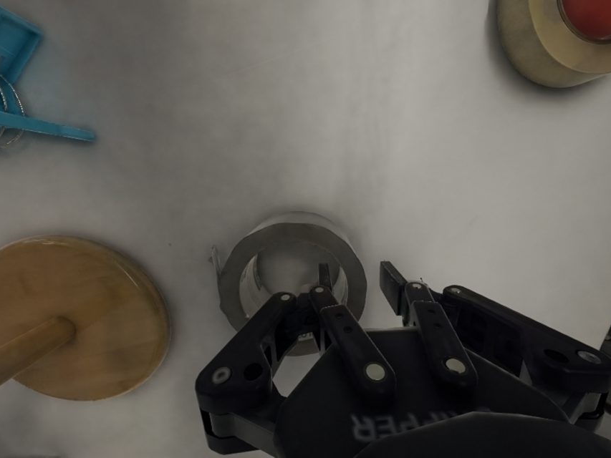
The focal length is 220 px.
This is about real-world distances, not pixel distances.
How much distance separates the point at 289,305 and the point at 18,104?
0.26 metres

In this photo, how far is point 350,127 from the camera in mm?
175

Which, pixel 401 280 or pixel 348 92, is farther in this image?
pixel 348 92

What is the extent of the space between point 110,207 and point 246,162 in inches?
4.74

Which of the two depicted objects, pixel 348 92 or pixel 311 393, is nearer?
pixel 311 393

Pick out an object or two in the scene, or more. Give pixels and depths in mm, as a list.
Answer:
- grey duct tape roll (244, 296): 166 mm
- wooden holder (69, 347): 212 mm

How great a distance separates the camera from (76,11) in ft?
0.55

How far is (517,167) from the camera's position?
177 millimetres

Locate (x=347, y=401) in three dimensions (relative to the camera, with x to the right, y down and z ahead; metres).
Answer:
(0.013, 0.050, 0.064)

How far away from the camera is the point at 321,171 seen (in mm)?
184

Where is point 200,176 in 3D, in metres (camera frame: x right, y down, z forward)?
(-0.084, -0.043, 0.189)

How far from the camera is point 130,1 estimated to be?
16.3 cm

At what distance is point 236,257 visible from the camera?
0.493 feet

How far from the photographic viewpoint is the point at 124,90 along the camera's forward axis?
0.579 ft

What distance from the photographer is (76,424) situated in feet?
0.83

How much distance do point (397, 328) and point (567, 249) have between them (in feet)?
0.74

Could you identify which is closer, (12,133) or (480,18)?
(480,18)

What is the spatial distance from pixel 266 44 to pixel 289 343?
7.94 inches
